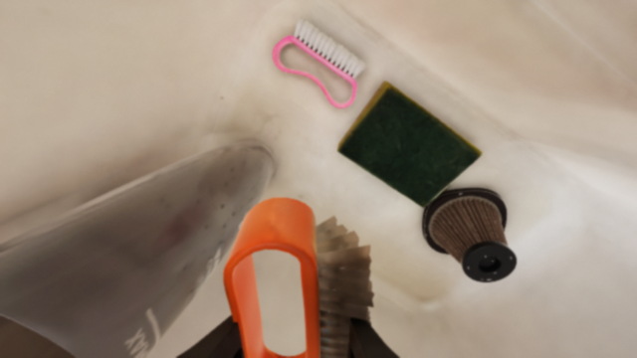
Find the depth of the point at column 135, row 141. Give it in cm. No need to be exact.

19

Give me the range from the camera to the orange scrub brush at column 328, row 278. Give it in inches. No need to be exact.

3

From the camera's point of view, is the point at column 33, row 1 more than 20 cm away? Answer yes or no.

No

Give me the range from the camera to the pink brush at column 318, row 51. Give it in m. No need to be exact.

0.23

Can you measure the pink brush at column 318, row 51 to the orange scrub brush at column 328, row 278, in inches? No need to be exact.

8

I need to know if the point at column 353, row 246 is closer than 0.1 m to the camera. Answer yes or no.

Yes

